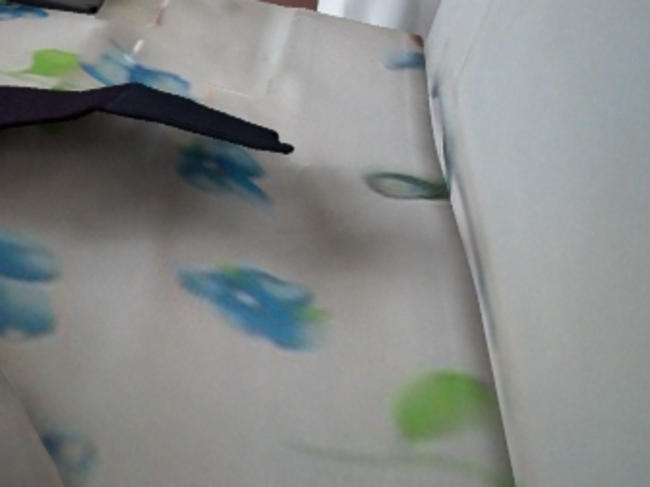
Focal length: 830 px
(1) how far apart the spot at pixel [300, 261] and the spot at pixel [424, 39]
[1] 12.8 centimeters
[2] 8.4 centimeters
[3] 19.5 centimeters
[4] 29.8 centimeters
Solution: 4
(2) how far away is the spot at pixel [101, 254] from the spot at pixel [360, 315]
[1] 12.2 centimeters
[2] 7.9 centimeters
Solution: 1
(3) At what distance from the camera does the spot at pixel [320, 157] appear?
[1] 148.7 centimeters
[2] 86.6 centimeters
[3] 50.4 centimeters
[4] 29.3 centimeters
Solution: 3
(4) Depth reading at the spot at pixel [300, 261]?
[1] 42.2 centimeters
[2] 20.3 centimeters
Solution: 1
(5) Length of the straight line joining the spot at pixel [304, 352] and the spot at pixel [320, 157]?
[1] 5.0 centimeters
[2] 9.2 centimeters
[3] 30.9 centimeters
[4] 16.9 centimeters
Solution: 4
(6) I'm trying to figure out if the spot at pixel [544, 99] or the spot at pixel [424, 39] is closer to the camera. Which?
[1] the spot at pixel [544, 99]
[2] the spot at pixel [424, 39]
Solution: 1
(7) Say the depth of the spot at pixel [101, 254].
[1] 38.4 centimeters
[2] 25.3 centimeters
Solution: 1
